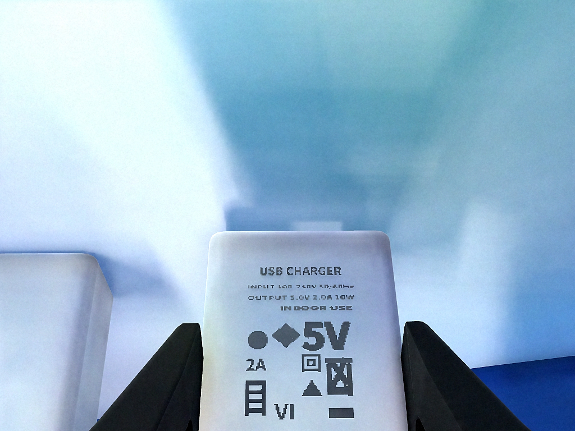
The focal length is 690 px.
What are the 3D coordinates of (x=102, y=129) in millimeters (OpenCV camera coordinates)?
(-30, -14, 111)

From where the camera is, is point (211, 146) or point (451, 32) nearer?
point (451, 32)

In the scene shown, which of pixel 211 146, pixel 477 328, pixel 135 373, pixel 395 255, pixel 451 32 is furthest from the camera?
pixel 135 373

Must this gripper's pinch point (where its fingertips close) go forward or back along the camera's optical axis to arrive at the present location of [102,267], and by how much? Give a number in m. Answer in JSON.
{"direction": "forward", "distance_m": 0.037}

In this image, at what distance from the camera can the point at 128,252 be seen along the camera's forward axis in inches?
5.65

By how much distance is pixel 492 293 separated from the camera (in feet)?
0.527

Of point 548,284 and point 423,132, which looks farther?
point 548,284

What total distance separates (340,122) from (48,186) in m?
0.054

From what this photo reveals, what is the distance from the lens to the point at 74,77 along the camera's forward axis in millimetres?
101

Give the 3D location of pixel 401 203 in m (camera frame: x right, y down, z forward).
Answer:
(0.022, -0.002, 0.130)

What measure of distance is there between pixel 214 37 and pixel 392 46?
0.98 inches

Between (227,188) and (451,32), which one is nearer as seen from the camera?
(451,32)

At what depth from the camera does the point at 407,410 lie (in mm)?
105

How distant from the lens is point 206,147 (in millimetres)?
115

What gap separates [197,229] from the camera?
0.136 m

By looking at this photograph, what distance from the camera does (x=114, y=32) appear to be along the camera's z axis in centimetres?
9.4

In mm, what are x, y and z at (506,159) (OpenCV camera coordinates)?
(38, -10, 119)

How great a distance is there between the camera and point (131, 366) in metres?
0.197

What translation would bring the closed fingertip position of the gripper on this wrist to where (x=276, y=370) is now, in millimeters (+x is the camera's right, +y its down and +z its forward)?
(-4, 3, -2)

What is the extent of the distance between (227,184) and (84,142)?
2.6 cm

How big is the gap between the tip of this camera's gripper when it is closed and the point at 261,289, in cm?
1.3

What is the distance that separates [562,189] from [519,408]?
8.9cm

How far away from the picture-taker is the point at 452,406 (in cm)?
8.0

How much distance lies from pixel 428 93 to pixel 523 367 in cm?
12.0

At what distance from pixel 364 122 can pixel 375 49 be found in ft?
0.050

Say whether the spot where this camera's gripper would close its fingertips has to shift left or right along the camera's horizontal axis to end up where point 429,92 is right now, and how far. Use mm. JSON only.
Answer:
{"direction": "right", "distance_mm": 19}

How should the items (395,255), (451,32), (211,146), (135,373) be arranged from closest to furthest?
1. (451,32)
2. (211,146)
3. (395,255)
4. (135,373)
